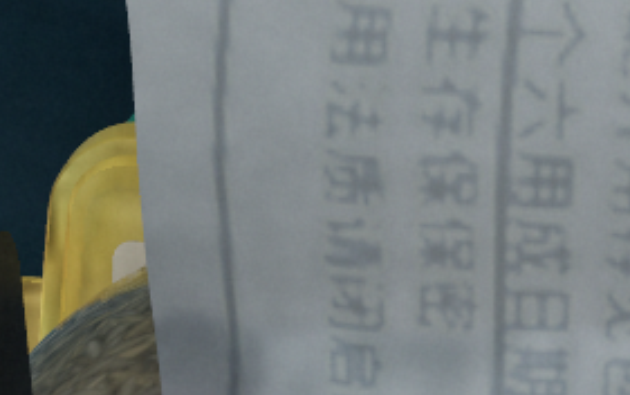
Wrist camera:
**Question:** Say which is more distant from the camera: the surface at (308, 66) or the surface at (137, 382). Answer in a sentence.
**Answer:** Looking at the surface at (308, 66) and the surface at (137, 382), the one further back is the surface at (137, 382).

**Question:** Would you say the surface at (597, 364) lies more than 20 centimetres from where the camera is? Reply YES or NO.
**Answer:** NO.

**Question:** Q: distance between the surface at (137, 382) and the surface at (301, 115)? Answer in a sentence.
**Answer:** The estimated distance from the surface at (301, 115) to the surface at (137, 382) is 10.3 centimetres.

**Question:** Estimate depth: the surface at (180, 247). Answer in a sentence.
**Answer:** From the viewpoint of this photo, the surface at (180, 247) is 10.4 centimetres away.

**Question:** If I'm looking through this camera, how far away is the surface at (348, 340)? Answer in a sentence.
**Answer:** From the viewpoint of this photo, the surface at (348, 340) is 10.1 centimetres away.

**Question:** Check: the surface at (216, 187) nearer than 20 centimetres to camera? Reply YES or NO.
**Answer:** YES.

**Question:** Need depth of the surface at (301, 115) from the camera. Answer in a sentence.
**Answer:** The camera is separated from the surface at (301, 115) by 9.6 centimetres.

